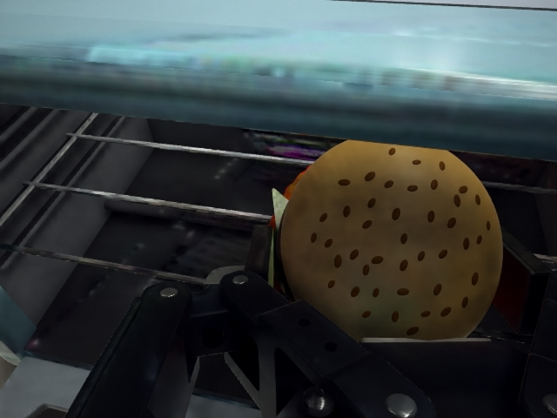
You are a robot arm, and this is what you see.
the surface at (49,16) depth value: 3.5 in.
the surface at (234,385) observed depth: 7.6 in.
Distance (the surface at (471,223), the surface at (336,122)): 2.5 in.
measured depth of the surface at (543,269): 4.9 in.
